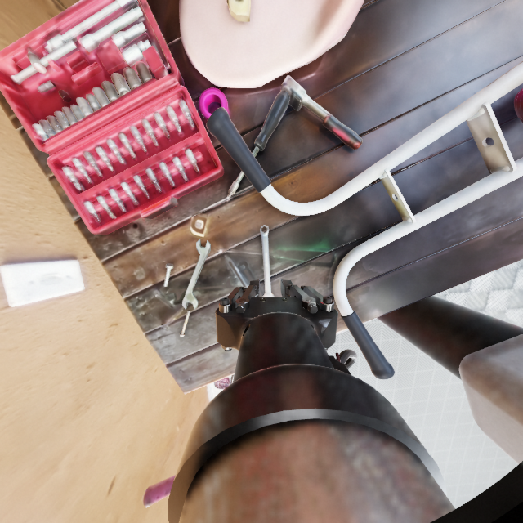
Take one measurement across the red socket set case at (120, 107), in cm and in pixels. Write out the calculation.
Physical size ~ 23.3 cm
Edges: (47, 153), (179, 71)
Size in the image = sqrt((179 - 47)**2 + (153 - 71)**2) = 155 px
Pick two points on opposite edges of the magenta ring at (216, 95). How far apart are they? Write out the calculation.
Physical size ~ 4.2 cm
Edges: (199, 107), (225, 96)
Size in the image = sqrt((225 - 199)**2 + (107 - 96)**2) = 28 px
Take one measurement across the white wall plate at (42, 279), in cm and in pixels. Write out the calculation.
Physical size ~ 8.1 cm
Edges: (38, 262), (47, 299)
Size in the image = sqrt((47 - 38)**2 + (299 - 262)**2) = 38 px
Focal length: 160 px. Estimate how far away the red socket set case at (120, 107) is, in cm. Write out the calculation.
Depth = focal length * physical size / size in the image = 160 * 23.3 / 155 = 24.1 cm
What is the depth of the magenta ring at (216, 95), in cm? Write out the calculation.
Depth = focal length * physical size / size in the image = 160 * 4.2 / 28 = 24.0 cm
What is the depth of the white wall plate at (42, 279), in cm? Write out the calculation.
Depth = focal length * physical size / size in the image = 160 * 8.1 / 38 = 34.1 cm
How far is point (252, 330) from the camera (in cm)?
8.6
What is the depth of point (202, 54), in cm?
22.1
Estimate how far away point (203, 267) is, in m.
0.29
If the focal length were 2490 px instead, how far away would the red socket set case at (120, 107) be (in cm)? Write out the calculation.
Depth = focal length * physical size / size in the image = 2490 * 23.3 / 155 = 374.3 cm
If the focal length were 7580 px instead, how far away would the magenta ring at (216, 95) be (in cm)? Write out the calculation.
Depth = focal length * physical size / size in the image = 7580 * 4.2 / 28 = 1137.0 cm
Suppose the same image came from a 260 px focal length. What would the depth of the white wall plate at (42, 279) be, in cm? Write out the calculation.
Depth = focal length * physical size / size in the image = 260 * 8.1 / 38 = 55.4 cm
